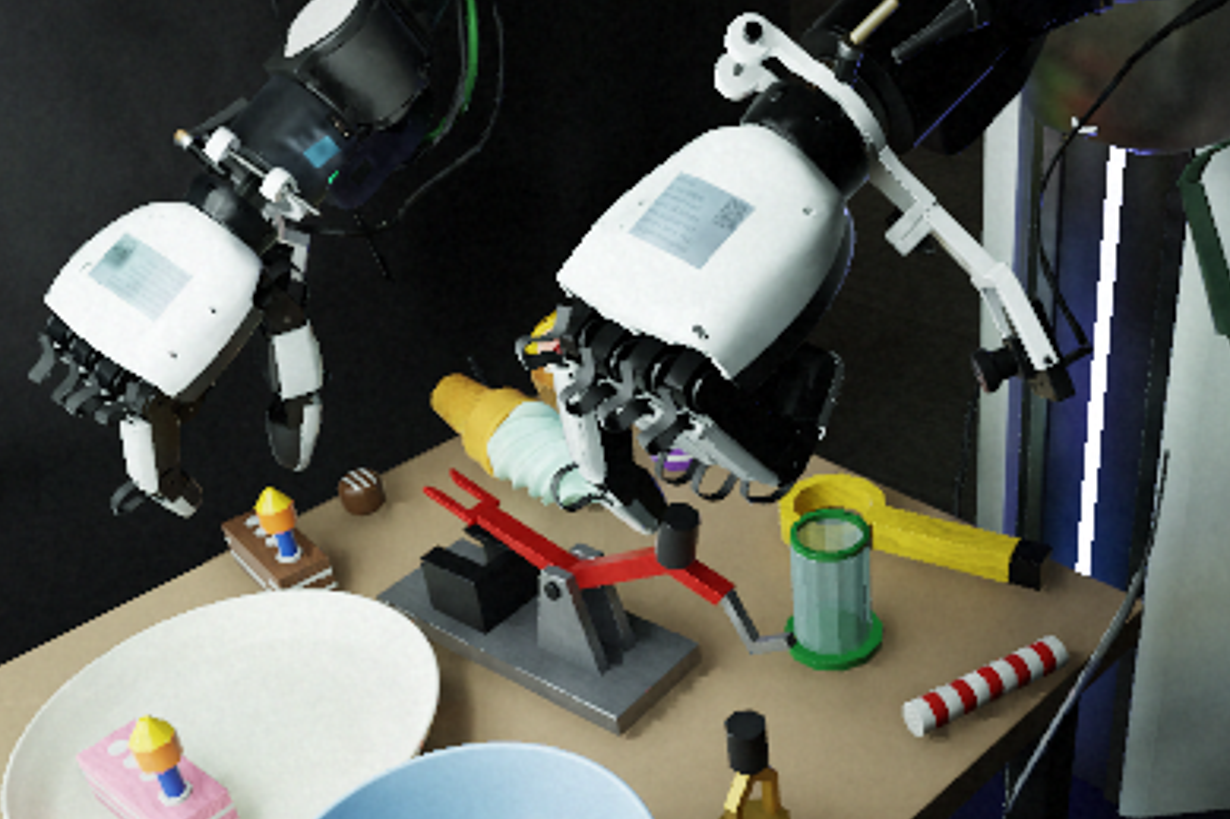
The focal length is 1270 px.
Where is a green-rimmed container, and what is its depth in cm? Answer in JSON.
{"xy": [836, 624], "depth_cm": 62.5}
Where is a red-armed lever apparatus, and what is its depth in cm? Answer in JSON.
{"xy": [494, 624], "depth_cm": 66.2}
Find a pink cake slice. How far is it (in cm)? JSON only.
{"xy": [112, 763], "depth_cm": 57.1}
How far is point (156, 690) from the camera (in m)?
0.654
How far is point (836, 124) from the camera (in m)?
0.438
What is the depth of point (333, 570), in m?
0.742
